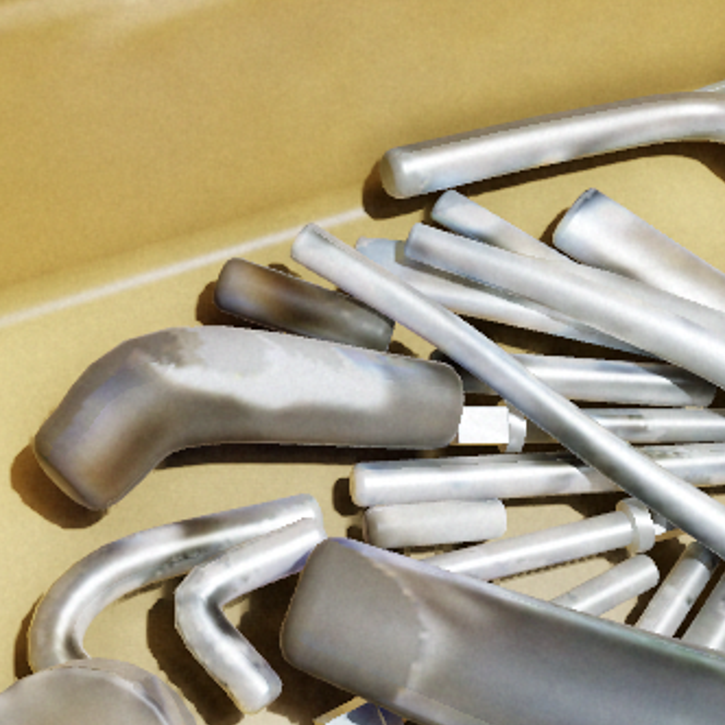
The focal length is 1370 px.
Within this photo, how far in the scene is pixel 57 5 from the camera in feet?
0.506

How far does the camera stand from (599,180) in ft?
0.710

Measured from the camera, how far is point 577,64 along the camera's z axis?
0.672 feet

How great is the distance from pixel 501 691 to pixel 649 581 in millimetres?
36

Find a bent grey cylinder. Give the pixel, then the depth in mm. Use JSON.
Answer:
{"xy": [407, 407], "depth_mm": 180}

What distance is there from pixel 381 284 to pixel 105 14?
53mm

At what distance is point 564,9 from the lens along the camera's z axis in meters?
0.193

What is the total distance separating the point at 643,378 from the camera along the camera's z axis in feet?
0.637

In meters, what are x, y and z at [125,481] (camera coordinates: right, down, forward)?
(-0.030, 0.015, 0.171)

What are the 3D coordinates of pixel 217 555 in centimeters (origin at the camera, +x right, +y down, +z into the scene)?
(-1.8, 2.4, 17.0)

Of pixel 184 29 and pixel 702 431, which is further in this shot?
pixel 702 431

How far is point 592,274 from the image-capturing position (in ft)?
0.651

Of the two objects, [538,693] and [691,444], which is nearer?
[538,693]

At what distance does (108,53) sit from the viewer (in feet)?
0.535

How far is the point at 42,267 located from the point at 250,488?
0.042 m

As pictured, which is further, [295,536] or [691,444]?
[691,444]

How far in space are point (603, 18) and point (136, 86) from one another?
0.071 meters

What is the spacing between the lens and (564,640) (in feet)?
0.531
